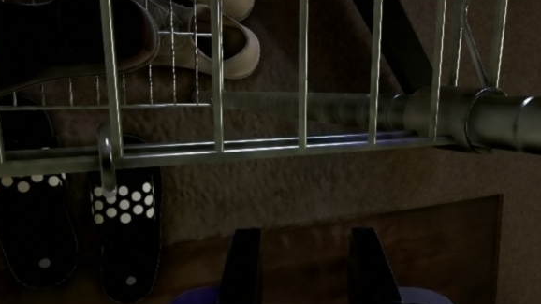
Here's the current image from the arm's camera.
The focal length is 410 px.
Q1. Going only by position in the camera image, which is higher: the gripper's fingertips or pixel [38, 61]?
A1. pixel [38, 61]

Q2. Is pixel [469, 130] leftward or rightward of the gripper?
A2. right

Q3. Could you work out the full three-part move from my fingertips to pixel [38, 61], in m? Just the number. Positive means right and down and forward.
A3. (-0.254, -0.037, +0.317)

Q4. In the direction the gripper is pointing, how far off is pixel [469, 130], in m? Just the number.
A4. 0.058

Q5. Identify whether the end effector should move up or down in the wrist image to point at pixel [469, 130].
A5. up

